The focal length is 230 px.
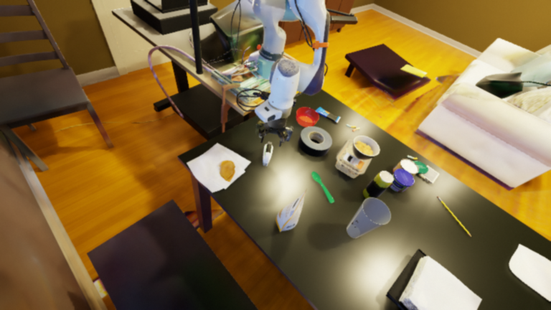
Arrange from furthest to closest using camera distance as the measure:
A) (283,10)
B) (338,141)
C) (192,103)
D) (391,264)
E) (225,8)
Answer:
(192,103) → (225,8) → (338,141) → (283,10) → (391,264)

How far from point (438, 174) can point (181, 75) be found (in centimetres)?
196.5

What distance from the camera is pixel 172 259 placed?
3.194ft

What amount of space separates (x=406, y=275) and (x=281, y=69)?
77.6 cm

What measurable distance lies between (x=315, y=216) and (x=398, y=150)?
648 mm

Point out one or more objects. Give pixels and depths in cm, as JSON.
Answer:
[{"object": "tall cup", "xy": [364, 223], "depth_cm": 74.7}, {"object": "grey tape roll", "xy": [313, 133], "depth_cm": 112.0}, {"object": "napkins", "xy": [207, 168], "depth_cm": 93.2}]

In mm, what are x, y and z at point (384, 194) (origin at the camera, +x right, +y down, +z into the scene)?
(476, 171, 1014)

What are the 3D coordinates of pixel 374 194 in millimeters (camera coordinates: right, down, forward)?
(397, 160, 933)

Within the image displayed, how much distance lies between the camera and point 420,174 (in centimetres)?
111.4

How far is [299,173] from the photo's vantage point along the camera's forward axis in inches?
39.53

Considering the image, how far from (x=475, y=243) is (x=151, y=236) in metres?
1.351

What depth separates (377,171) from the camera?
1.094m

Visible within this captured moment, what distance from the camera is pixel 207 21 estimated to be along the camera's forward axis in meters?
1.607

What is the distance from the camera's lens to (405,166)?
105.9 cm

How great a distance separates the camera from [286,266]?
75.2cm

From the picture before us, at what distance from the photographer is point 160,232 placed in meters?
1.032

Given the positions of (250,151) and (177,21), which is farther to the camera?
(177,21)

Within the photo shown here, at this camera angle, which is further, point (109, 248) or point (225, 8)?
point (225, 8)
